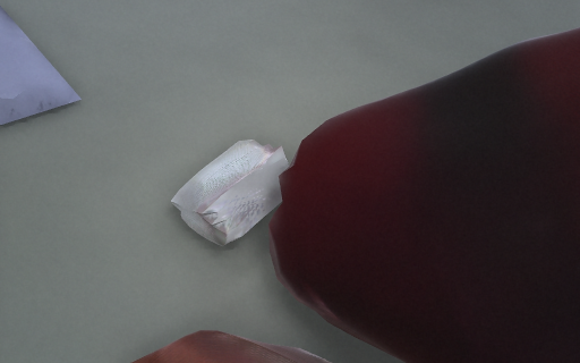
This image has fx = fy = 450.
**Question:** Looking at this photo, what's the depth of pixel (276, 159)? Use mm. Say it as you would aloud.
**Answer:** Two hundred three millimetres.

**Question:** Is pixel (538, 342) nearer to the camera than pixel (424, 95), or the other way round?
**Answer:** Pixel (538, 342).

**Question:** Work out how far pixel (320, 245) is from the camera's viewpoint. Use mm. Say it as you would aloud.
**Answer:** One hundred fifty-six millimetres.

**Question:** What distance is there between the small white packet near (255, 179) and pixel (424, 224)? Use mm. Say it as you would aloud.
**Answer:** Eighty-five millimetres.

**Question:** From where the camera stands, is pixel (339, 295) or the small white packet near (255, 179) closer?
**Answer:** Pixel (339, 295).

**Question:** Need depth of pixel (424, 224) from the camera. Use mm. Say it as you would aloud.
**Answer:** One hundred thirty-two millimetres.

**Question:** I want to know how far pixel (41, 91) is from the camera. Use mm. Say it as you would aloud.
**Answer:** Two hundred twelve millimetres.

